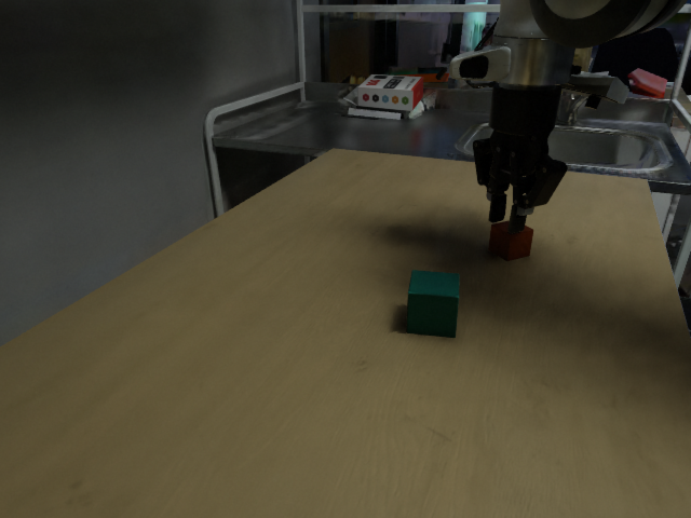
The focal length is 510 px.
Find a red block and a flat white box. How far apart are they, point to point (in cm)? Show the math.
Red block: at (507, 248), depth ≈ 66.4 cm
Flat white box: at (393, 112), depth ≈ 148.1 cm
Offset across the image ≈ 41.7 cm
Depth offset = 148.1 - 66.4 = 81.7 cm
Total distance = √(offset across the image² + depth offset²) = √(41.7² + 81.7²) = 91.7 cm
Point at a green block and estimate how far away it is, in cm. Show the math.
Pixel: (438, 295)
Edge pixels: (430, 335), (435, 271)
Size in pixels = √((435 - 430)² + (335 - 271)²) = 64 px
Physical size ≈ 6.7 cm
Depth = focal length × physical size / size in pixels = 510 × 6.7 / 64 = 53.4 cm
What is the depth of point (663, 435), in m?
0.406
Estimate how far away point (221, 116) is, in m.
1.402
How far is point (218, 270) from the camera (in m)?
0.665
